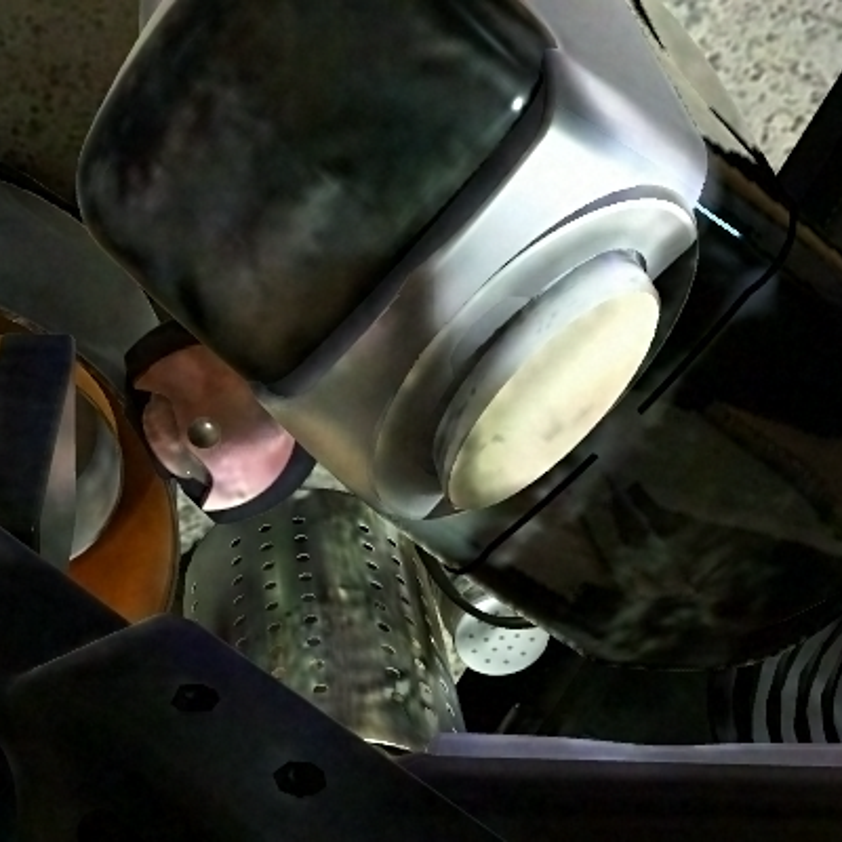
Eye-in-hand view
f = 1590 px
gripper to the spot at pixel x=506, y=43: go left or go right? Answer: Right
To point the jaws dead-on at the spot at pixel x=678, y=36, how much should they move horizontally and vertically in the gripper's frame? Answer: Right 10.7 cm, down 4.1 cm
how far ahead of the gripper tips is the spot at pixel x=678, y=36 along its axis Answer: 30.6 cm
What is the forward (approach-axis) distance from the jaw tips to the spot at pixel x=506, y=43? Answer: 9.8 cm
